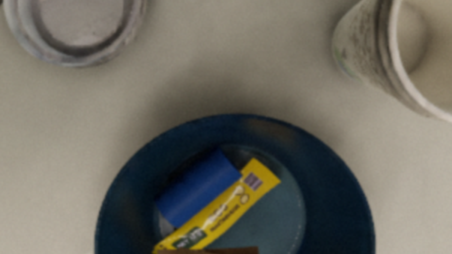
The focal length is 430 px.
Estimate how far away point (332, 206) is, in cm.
29.6
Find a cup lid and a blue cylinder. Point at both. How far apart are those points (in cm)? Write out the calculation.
Cup lid: at (53, 14), depth ≈ 29.5 cm
Blue cylinder: at (206, 187), depth ≈ 29.5 cm
Difference across the image ≈ 15.9 cm
Depth difference = 29.5 − 29.5 = 0.0 cm
Distance = √(difference across the image² + depth difference²) = √(15.9² + 0.0²) = 15.9 cm
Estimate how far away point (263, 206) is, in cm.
32.8
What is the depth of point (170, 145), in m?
0.28
